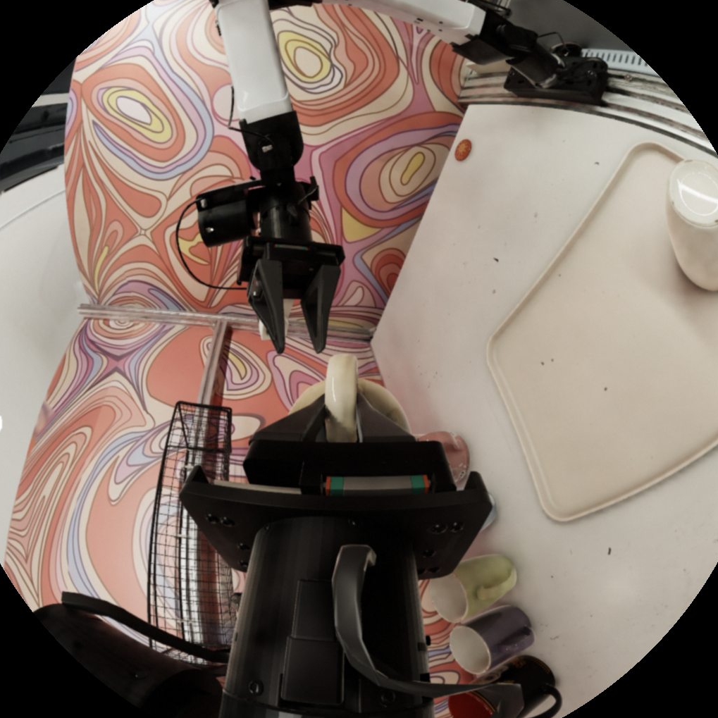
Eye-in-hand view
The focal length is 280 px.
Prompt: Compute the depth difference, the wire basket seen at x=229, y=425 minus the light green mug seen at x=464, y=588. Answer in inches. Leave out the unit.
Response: 6.9

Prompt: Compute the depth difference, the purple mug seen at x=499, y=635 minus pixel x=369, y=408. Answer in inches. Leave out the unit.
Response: 2.4

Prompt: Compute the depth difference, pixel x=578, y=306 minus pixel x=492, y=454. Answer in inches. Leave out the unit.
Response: -4.5

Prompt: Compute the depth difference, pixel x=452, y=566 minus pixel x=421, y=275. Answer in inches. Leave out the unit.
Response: -19.8

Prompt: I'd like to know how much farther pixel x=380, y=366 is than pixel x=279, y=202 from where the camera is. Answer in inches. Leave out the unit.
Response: 19.9

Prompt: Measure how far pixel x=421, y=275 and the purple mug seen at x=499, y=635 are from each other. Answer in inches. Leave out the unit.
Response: 26.0

